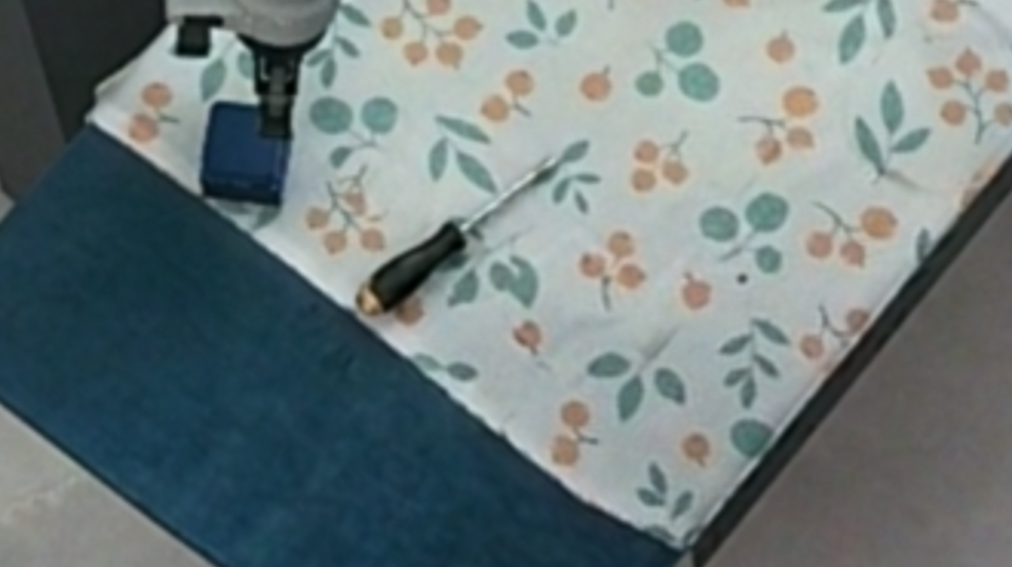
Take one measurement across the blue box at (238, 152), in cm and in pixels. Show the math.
True size ~ 6.9 cm
Endpoints: (202, 146), (287, 161)
Size in pixels = sqrt((287 - 202)**2 + (161 - 146)**2) = 86 px
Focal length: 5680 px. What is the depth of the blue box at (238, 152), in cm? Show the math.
Depth = focal length * true size / size in pixels = 5680 * 6.9 / 86 = 455.7 cm
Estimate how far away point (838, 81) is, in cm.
452.5
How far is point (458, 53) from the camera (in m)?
4.529
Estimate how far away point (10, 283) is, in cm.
444.8
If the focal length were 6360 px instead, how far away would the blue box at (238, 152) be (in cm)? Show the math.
Depth = focal length * true size / size in pixels = 6360 * 6.9 / 86 = 510.3 cm
